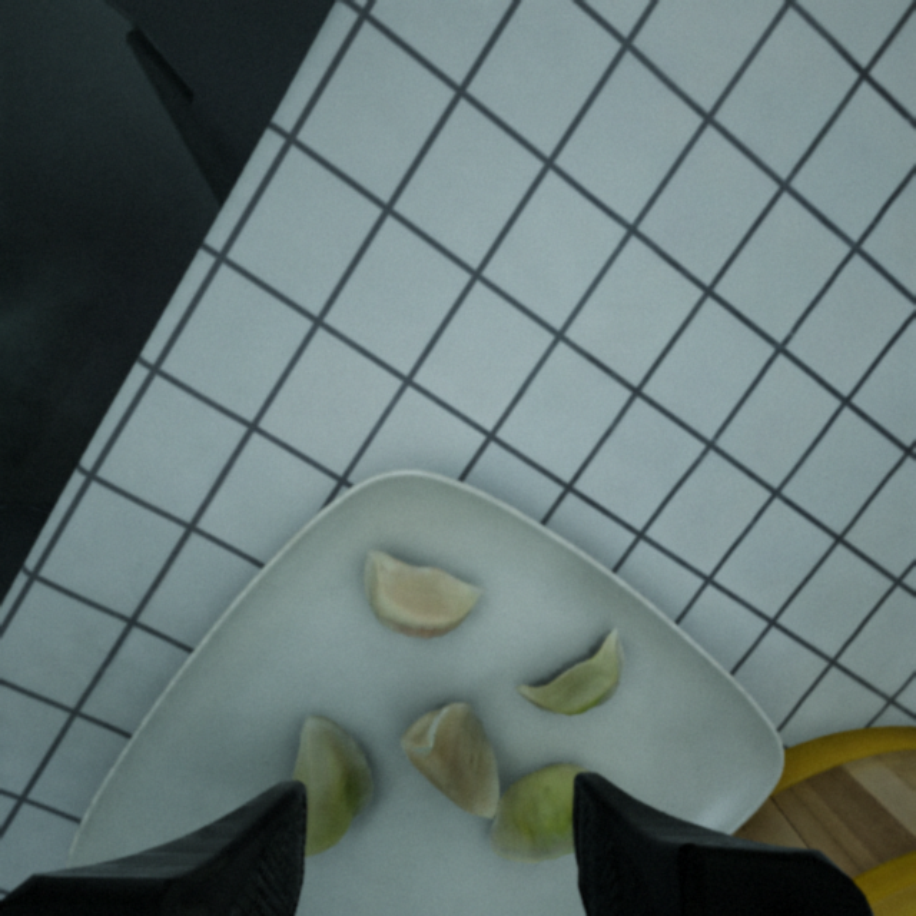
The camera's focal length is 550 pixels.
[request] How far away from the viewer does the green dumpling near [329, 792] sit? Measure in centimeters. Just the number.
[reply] 21.1
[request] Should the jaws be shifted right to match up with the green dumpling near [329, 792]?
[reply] No.
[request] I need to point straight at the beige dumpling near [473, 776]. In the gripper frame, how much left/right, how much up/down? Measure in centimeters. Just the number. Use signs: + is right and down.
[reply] (1.0, 2.8)
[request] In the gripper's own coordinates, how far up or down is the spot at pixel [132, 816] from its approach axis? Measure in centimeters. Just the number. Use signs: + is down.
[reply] 4.4
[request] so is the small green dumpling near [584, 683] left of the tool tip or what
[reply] No.
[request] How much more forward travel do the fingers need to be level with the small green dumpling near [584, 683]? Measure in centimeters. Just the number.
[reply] 8.8
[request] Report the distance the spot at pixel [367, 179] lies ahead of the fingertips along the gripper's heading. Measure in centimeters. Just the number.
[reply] 3.8
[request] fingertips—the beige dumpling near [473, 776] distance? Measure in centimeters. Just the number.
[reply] 9.4
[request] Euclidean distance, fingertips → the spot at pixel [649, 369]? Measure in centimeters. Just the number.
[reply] 17.1
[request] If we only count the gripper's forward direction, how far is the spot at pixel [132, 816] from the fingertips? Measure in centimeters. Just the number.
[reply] 9.1
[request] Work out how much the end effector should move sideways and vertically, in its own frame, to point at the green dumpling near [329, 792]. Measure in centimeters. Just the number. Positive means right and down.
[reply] (-4.5, 2.9)
